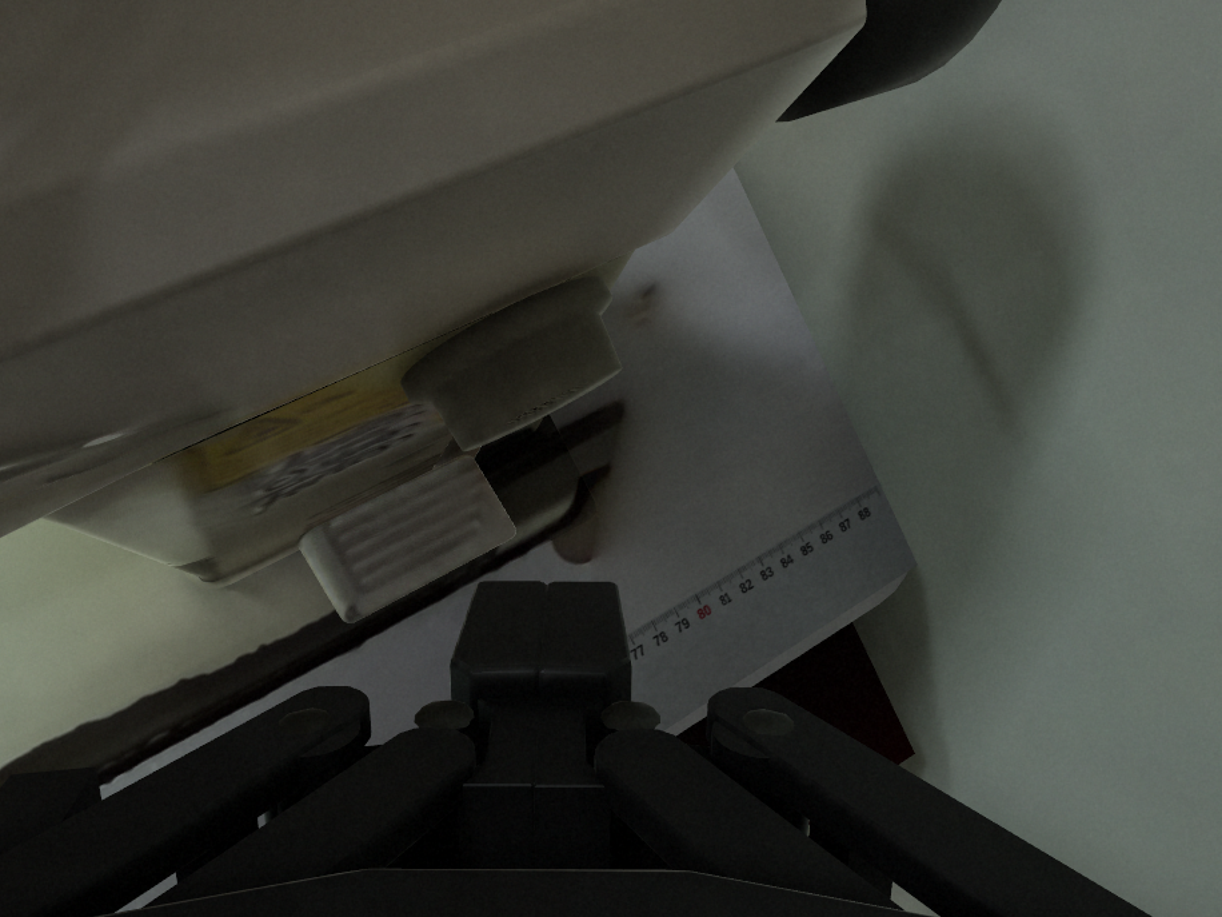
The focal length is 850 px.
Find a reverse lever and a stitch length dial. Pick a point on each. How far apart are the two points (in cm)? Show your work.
Reverse lever: pixel (426, 523), depth ~ 22.0 cm
Stitch length dial: pixel (498, 366), depth ~ 16.1 cm
Offset across the image ~ 4.0 cm
Depth offset = 22.0 - 16.1 = 5.9 cm
Straight-line distance = sqrt(offset across the image**2 + depth offset**2) = sqrt(4.0**2 + 5.9**2) = 7.1 cm
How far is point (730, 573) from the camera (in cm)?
32.2
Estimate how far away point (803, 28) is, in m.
0.105
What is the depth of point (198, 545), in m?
0.216
